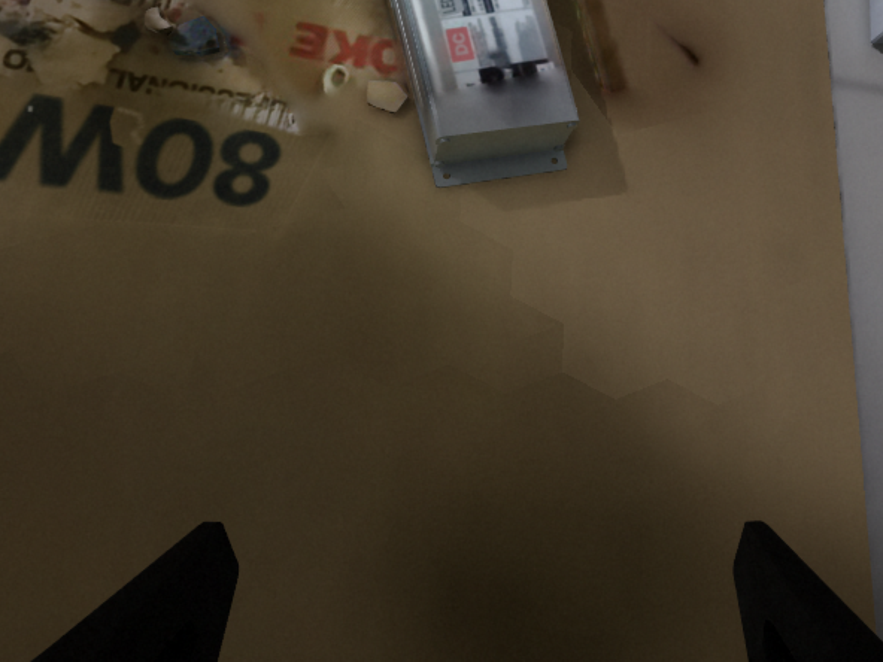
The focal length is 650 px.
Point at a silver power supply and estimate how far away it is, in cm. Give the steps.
Position in the image: (478, 125)
Edge pixels: (407, 74), (556, 37)
Span in the image = sqrt((556 - 407)**2 + (74 - 37)**2) = 154 px
True span ~ 8.5 cm
Depth = focal length * true span / span in the image = 650 * 8.5 / 154 = 35.9 cm
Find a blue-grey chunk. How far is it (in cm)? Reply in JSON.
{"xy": [206, 42], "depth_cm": 34.1}
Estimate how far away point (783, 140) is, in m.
0.419
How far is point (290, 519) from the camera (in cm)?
30.2
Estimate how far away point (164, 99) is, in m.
0.335
